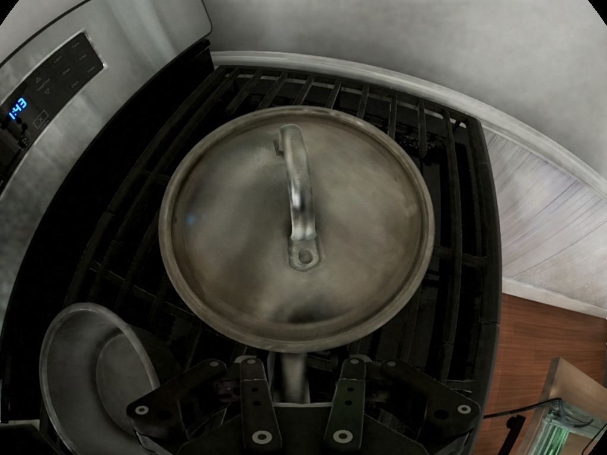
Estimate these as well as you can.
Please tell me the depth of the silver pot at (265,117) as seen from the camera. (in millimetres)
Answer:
~203 mm.
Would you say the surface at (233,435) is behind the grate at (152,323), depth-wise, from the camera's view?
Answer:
No.
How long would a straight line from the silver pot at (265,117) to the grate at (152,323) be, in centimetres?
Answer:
~23.1 cm.
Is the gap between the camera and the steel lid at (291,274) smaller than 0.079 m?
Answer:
No.
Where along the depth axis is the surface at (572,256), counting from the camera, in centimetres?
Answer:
~65.7 cm.
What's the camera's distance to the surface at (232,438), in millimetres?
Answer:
~62 mm.
